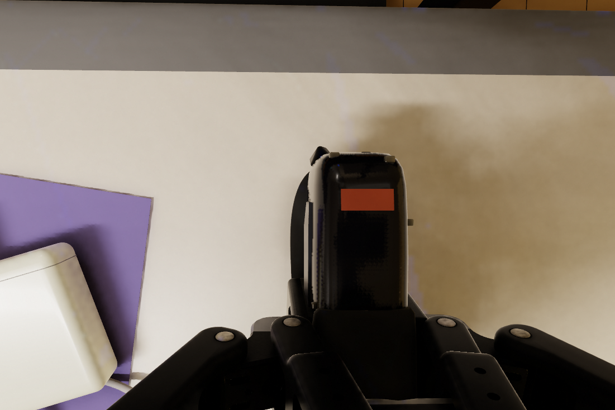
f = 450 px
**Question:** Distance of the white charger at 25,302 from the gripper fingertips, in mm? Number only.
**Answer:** 129

